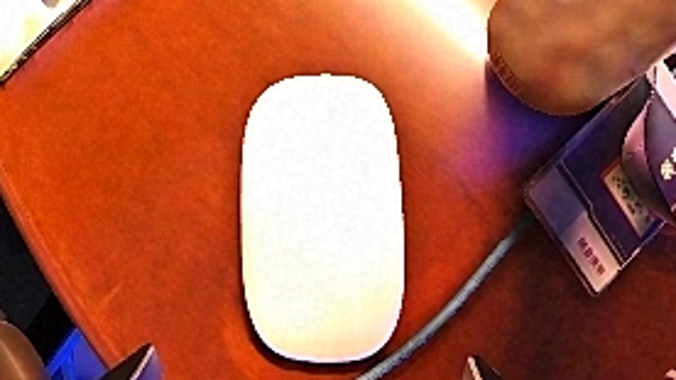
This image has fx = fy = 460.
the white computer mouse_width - 57 millimetres
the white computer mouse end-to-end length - 112 millimetres
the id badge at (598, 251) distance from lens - 168 millimetres
